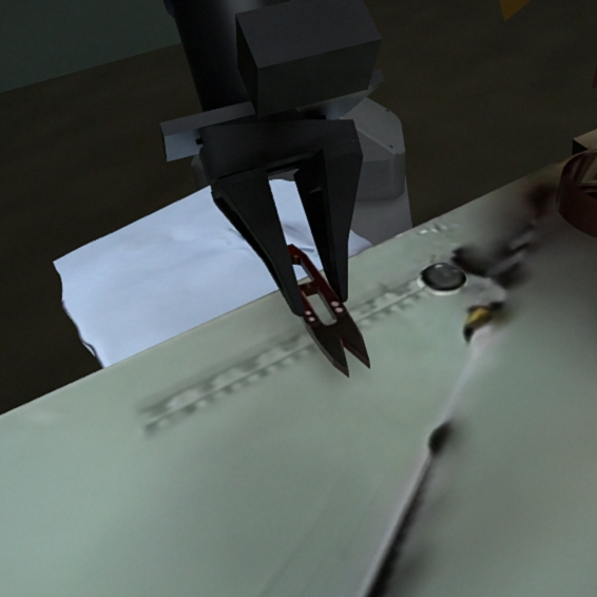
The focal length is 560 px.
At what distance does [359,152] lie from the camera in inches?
10.09

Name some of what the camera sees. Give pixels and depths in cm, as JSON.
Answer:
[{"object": "thread snips", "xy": [334, 330], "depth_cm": 27.6}]

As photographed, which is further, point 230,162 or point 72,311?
point 72,311

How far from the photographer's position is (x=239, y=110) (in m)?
0.243

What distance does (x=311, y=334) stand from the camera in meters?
0.280

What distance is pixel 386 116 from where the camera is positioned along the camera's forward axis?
4.296 ft

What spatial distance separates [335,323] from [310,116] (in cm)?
10.7

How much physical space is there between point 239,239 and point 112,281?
13.9 cm

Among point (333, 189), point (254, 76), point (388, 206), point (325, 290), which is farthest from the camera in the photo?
point (388, 206)

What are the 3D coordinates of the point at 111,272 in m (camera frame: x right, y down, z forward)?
(-0.195, -0.027, 0.585)

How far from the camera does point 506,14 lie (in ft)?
0.661

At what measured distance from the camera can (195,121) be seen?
24.0 centimetres

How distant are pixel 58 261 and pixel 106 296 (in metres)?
0.086

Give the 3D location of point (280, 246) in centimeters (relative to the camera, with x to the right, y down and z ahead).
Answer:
(-0.9, -2.4, 26.1)

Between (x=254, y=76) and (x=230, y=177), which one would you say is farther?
(x=230, y=177)

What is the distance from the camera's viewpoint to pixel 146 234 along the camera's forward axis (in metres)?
0.630

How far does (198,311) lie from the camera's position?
1.774ft

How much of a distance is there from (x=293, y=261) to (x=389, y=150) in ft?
3.093
